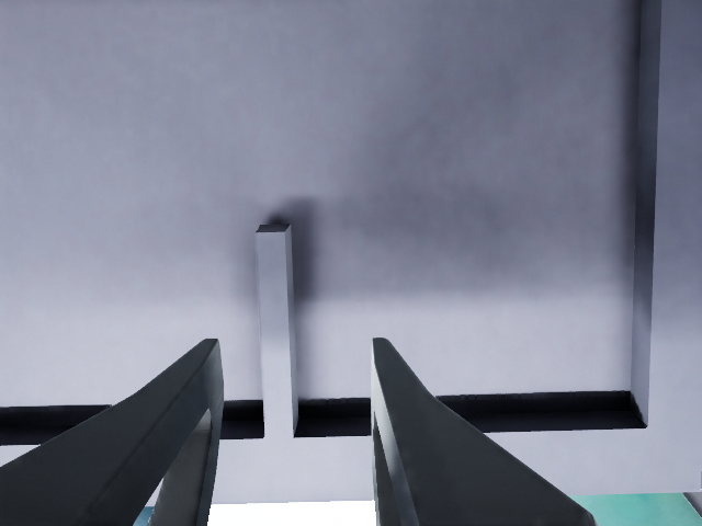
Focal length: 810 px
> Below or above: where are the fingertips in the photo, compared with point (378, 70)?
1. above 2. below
2
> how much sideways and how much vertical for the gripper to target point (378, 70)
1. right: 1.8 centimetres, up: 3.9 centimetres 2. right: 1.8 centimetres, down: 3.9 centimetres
1
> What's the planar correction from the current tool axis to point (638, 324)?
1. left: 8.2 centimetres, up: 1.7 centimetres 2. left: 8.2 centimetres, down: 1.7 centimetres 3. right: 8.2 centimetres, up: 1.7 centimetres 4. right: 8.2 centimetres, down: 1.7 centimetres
4
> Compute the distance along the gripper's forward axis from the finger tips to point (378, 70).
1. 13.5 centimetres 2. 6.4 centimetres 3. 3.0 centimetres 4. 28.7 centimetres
2
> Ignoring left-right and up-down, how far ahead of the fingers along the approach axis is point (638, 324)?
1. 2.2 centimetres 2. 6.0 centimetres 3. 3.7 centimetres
3
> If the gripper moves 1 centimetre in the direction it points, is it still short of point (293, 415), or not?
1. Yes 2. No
1
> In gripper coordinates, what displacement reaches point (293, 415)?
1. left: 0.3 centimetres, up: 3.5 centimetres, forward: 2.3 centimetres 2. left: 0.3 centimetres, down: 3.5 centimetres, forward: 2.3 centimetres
2
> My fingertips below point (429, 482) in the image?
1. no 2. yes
1
